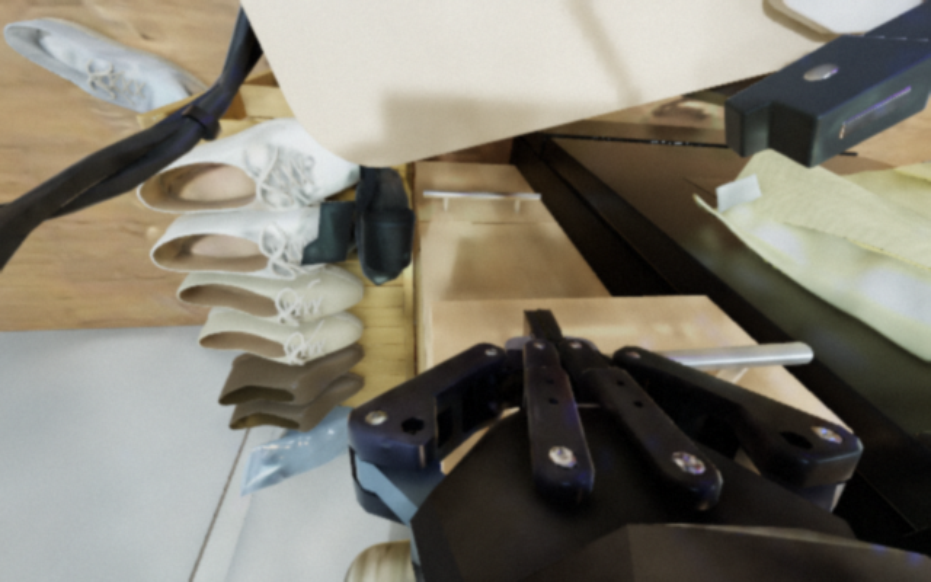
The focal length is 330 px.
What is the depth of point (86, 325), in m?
1.01
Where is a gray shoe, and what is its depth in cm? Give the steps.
Position in the image: (147, 86)
Edges: (91, 95), (113, 41)
Size in the image = sqrt((113 - 91)^2 + (95 - 41)^2) = 58 px
Physical size: about 11.1 cm
Distance from the camera = focal length * physical size / size in the image = 330 * 11.1 / 58 = 63.2 cm
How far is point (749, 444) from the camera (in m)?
0.09
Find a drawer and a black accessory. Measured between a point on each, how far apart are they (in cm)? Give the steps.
Drawer: at (448, 192), depth: about 53.9 cm
Black accessory: at (376, 232), depth: about 36.4 cm
Gap in the image plane: about 11.9 cm
Depth gap = 53.9 - 36.4 = 17.5 cm
Total distance = sqrt(gap in the image plane^2 + depth gap^2) = sqrt(11.9^2 + 17.5^2) = 21.2 cm
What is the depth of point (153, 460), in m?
0.75
